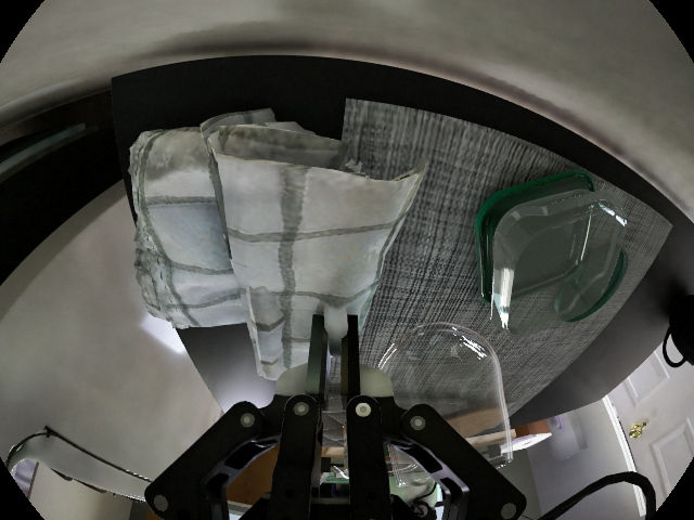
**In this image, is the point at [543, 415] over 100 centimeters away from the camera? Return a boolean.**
false

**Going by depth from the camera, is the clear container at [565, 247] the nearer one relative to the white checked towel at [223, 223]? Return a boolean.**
false

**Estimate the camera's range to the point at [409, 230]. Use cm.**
14.6 centimeters

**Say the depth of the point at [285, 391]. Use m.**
0.093 meters

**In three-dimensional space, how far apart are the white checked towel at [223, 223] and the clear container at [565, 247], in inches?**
7.7 inches

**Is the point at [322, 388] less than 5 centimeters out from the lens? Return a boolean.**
false

